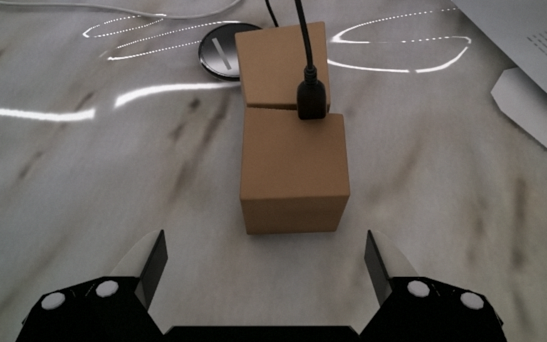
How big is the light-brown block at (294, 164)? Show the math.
Real size ≈ 7.3 cm
Edges: (294, 110), (294, 233)
Size in the image = 233 − 110 = 123 px
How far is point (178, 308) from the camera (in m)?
0.217
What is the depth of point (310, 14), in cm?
33.6
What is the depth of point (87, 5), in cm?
33.8
